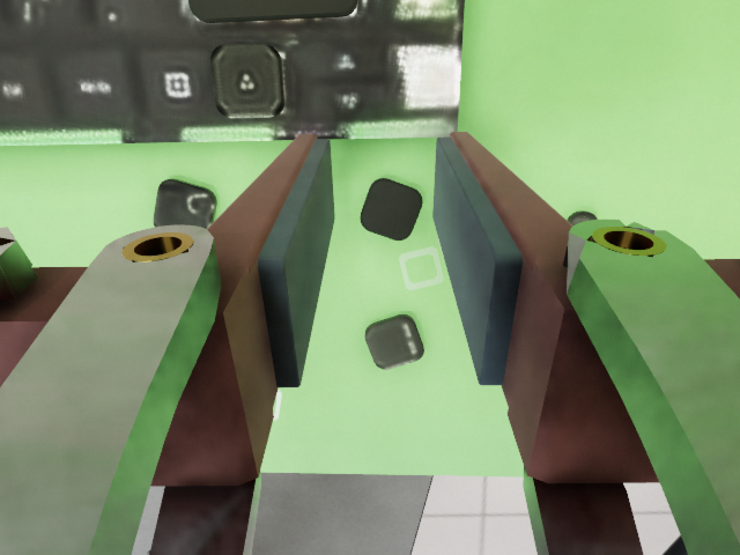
The range from the camera to the black keycap @ (382, 202) is 125 mm.
The estimated depth of the keyboard key @ (257, 90) from the camera is 113 mm.
The estimated distance from the black keycap @ (382, 202) to the keyboard key @ (257, 90) is 42 mm.
The spot at pixel (557, 503) and the spot at pixel (36, 45) differ in depth, and the closer of them is the spot at pixel (557, 503).
The z-distance from the camera to the spot at pixel (275, 222) is 61 mm.
The camera's distance to the spot at pixel (65, 116) comes out to 118 mm.
